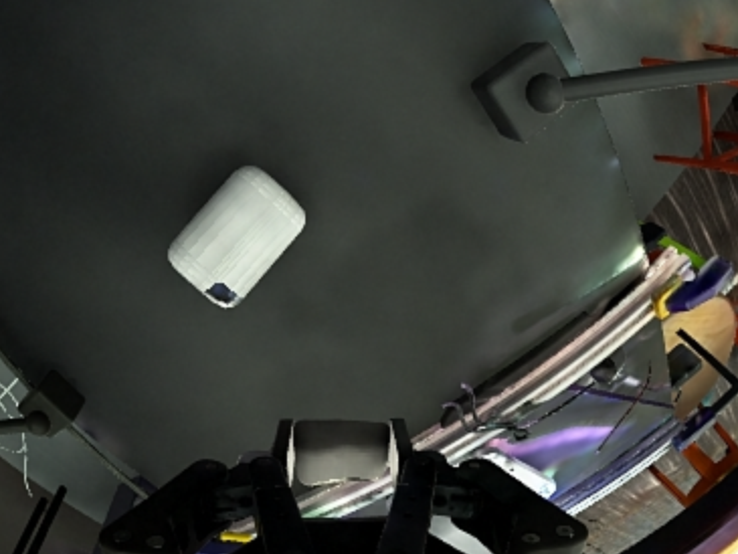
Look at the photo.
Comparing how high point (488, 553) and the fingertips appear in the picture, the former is lower.
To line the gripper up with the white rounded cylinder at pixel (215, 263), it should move 7.2 centimeters left and 7.5 centimeters up.
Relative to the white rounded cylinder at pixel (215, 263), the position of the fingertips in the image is lower.
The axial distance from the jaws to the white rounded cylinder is 5.8 centimeters.
